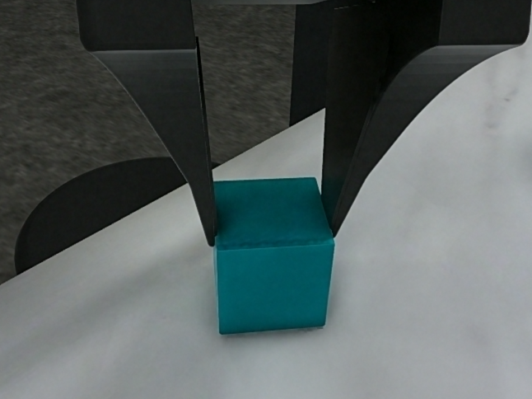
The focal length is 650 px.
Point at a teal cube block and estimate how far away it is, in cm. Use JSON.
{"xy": [271, 283], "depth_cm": 22.6}
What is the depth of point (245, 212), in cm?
22.8
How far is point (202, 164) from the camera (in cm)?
18.3
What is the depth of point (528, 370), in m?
0.24
